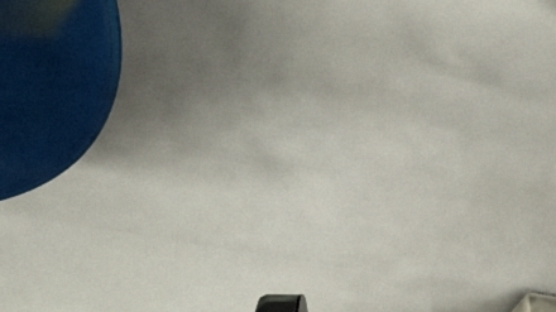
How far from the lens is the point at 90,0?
0.625 ft

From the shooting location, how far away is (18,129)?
22.6cm

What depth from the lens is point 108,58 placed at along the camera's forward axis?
180 millimetres

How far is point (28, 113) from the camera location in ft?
0.73

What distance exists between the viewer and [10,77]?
232 millimetres

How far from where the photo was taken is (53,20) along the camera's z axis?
221mm
